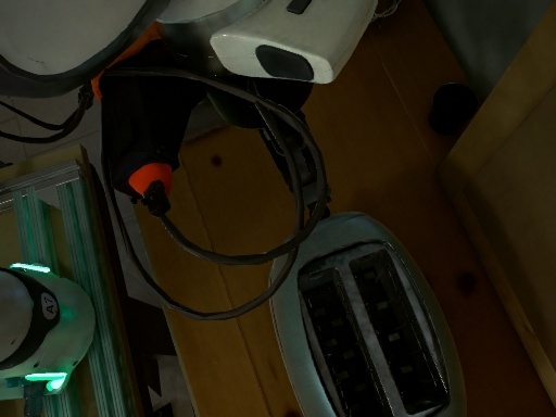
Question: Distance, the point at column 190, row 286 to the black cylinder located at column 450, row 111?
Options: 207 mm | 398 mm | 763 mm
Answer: 398 mm

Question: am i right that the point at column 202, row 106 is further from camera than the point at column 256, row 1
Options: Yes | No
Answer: Yes

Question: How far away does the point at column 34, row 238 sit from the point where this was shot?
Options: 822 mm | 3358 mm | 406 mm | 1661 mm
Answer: 822 mm

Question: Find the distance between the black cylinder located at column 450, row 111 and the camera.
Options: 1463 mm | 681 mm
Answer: 681 mm

